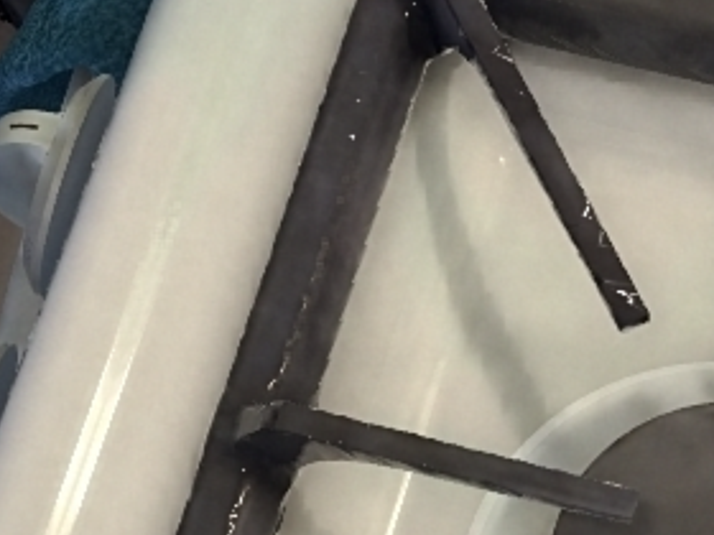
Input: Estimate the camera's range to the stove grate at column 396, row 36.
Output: 62.7 centimeters
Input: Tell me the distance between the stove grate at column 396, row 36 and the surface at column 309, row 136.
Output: 3.1 centimeters
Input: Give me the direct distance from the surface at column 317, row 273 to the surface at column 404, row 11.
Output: 6.7 centimeters
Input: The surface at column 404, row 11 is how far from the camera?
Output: 62.9 centimeters
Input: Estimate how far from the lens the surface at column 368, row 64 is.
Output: 62.4 centimeters
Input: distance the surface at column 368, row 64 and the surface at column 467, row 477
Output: 10.9 centimeters
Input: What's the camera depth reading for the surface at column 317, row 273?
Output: 60.6 centimeters
